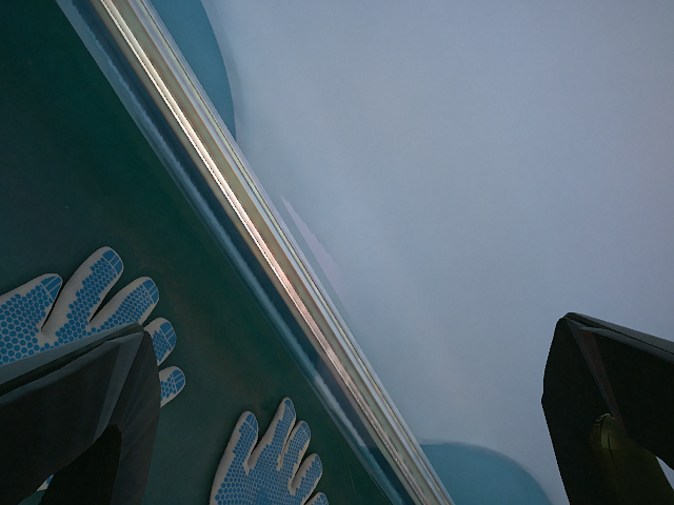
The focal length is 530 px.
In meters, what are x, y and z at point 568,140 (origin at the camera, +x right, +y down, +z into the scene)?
(0.188, -0.091, 0.434)

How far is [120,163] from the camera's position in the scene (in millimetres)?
450

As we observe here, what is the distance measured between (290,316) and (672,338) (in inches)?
14.83

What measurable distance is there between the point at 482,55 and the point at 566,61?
0.062 meters

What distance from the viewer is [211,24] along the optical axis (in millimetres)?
434

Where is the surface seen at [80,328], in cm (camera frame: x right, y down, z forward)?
(-17.1, 5.1, 34.7)

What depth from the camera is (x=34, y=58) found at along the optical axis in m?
0.404

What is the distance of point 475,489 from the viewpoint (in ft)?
2.141

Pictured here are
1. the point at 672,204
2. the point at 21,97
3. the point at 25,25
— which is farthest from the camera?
the point at 672,204

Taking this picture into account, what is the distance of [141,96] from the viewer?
0.491 m

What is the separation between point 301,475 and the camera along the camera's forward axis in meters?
0.520

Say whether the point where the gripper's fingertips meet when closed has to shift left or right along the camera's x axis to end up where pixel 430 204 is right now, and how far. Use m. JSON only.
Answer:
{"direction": "right", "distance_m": 0.081}

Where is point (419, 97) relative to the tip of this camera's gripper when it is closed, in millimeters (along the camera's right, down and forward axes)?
(66, -144, 357)

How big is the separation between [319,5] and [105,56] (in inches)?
8.38

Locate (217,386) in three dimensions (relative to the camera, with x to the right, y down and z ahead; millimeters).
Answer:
(-106, 119, 464)

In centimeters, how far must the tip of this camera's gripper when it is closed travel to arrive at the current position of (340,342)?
43.7

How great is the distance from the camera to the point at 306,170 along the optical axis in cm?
47.8

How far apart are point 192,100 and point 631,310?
43.6 cm

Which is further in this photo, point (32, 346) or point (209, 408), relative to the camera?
point (209, 408)

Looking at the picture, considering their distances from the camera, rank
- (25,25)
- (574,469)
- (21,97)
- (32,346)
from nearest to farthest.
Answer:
1. (574,469)
2. (32,346)
3. (21,97)
4. (25,25)

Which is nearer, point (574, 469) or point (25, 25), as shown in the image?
point (574, 469)

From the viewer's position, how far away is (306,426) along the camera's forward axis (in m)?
0.557

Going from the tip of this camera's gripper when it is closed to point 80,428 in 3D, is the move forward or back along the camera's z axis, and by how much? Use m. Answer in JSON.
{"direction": "back", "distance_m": 0.023}

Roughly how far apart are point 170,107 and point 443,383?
0.388 m

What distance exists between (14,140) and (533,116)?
1.279 ft

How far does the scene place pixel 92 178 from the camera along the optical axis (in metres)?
0.415

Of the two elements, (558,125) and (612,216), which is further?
(612,216)
